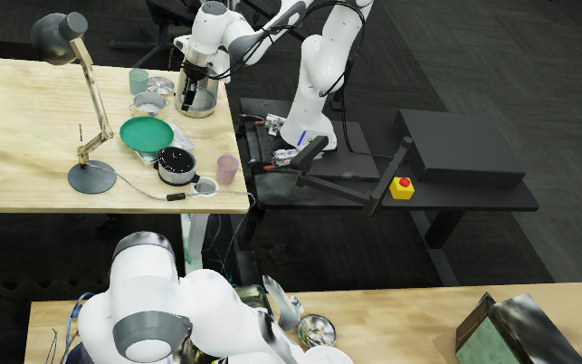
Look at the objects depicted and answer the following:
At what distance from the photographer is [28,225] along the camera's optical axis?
2.49 metres

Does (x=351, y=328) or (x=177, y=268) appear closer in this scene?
(x=351, y=328)

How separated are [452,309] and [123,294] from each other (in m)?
1.31

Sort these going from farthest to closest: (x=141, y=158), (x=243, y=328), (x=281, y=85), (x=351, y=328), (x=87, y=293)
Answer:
(x=281, y=85)
(x=141, y=158)
(x=351, y=328)
(x=87, y=293)
(x=243, y=328)

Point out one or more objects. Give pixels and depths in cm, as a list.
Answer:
- desk lamp [56,44]: 153.3 cm
- box [536,349]: 153.3 cm
- office chair [180,6]: 322.6 cm
- green plate [153,130]: 198.1 cm

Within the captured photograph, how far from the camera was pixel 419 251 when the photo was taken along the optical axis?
2962 millimetres

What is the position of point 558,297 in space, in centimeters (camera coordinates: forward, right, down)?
(203.2, 92.4, 40.0)

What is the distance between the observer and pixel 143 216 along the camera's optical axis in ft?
8.80

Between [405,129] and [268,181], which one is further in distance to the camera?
[405,129]

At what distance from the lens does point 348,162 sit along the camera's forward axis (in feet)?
7.36

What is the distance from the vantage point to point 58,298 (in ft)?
7.47

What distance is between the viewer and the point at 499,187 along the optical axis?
2386 millimetres

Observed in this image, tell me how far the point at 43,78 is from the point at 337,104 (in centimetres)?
120.5

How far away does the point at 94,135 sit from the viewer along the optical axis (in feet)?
6.35

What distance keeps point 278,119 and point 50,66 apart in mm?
905

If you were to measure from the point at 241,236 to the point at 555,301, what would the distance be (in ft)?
4.18

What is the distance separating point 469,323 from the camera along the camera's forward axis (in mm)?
1733

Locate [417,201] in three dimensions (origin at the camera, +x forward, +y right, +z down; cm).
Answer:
(220.5, 48.2, 7.4)
